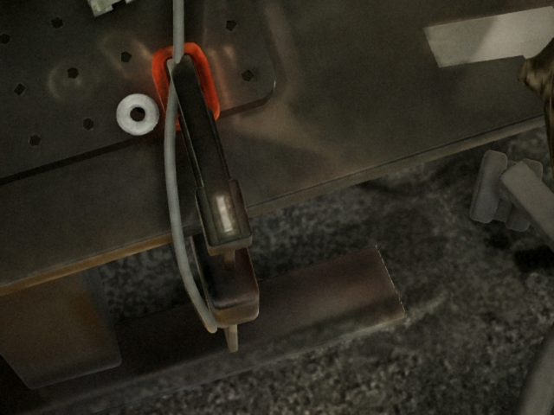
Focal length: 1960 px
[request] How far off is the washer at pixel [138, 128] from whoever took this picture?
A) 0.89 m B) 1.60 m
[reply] A
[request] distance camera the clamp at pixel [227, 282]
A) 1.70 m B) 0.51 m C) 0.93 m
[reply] C
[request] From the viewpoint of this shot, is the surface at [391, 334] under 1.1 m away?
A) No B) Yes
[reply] A
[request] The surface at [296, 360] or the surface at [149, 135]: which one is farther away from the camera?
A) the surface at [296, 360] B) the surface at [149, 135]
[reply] A
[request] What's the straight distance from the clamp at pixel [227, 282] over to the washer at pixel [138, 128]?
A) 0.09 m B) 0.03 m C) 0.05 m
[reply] A
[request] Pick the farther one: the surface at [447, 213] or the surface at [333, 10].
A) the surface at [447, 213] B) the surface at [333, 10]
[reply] A
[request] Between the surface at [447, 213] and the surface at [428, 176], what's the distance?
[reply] 0.04 m.
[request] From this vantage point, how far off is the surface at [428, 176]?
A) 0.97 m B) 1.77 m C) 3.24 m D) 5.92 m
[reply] B
